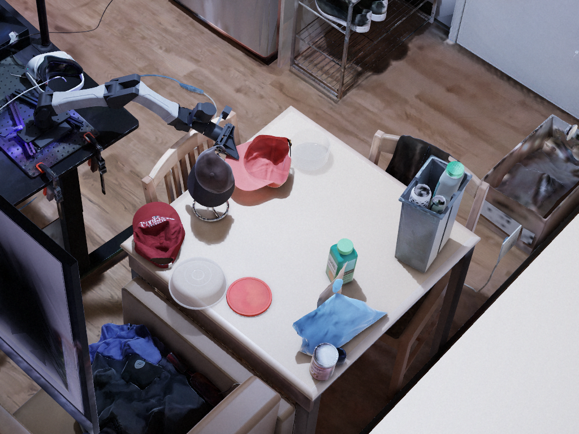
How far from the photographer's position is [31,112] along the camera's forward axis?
472.4cm

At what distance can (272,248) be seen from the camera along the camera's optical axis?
455.2cm

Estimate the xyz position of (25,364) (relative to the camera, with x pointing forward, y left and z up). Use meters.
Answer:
(3.536, 0.725, -0.406)

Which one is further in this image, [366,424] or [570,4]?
[570,4]

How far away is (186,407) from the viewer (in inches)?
171.51

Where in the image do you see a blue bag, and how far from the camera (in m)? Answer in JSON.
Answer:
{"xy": [335, 316], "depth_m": 4.253}

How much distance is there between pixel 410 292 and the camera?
447.0 cm

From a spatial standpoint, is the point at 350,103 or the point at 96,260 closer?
the point at 96,260

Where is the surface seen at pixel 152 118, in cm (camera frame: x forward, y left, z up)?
(590.8, 62.7, 45.3)

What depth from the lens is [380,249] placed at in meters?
4.573

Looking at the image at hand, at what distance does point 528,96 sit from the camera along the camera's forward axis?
6097 mm

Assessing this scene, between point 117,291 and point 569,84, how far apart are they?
2277mm

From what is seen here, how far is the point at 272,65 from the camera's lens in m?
6.141

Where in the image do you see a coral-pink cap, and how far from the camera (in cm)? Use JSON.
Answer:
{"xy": [270, 159], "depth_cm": 476.4}

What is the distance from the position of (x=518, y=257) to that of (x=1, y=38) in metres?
2.341

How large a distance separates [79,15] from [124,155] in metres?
0.914

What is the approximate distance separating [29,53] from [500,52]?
7.635 ft

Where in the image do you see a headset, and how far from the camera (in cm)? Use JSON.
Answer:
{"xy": [37, 64], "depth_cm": 474.4}

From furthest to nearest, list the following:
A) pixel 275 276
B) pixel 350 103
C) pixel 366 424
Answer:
1. pixel 350 103
2. pixel 366 424
3. pixel 275 276

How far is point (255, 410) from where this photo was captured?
13.427 ft
